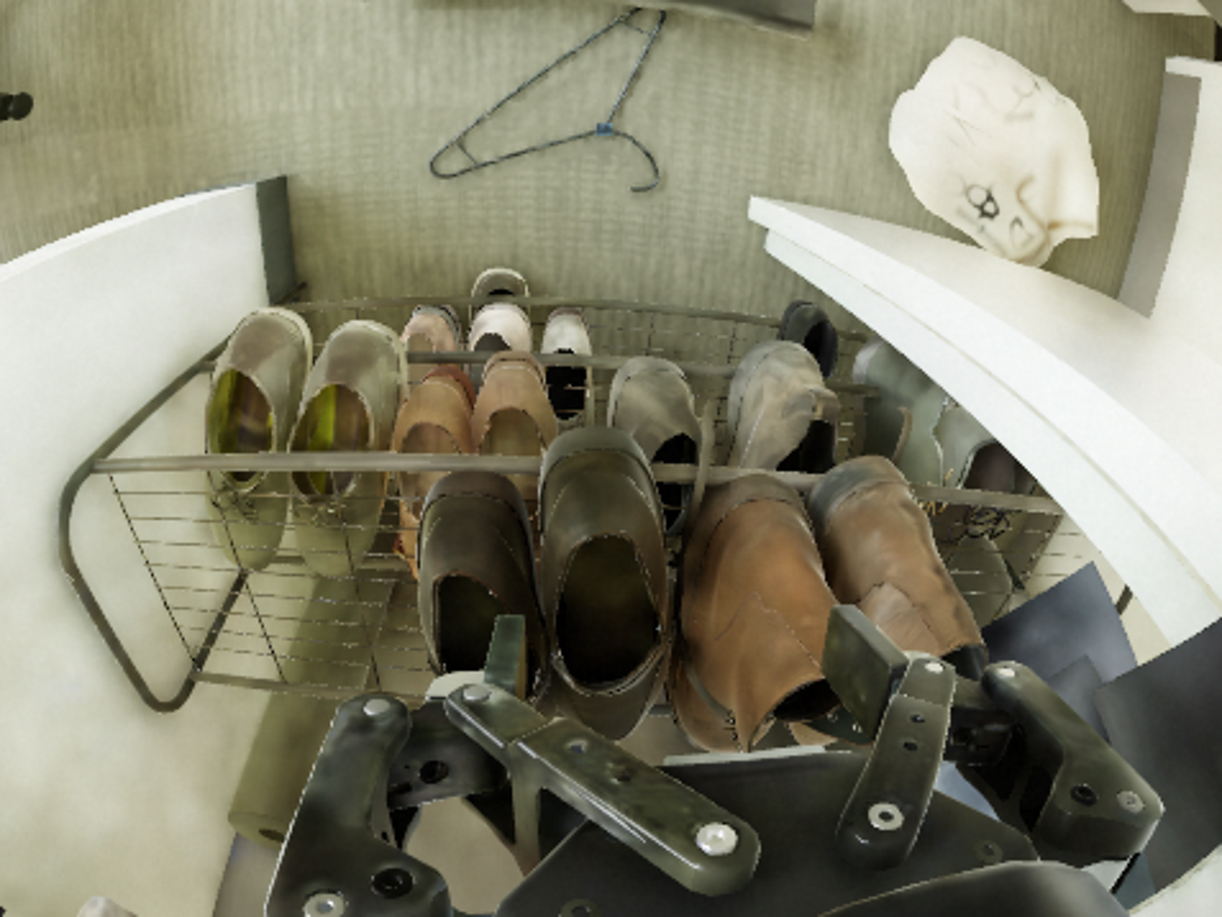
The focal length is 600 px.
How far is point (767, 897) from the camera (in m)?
0.063
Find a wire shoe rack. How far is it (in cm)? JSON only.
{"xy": [244, 462], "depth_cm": 40.6}
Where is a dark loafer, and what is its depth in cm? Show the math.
Position in the image: (582, 567)
Opposite edges: (540, 589), (668, 578)
Apparent size = sqrt((668 - 540)^2 + (589 - 578)^2) = 128 px
Real size: about 8.5 cm
Depth = focal length * real size / apparent size = 600 * 8.5 / 128 = 39.8 cm
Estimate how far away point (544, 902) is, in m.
0.066
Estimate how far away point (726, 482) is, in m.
0.411
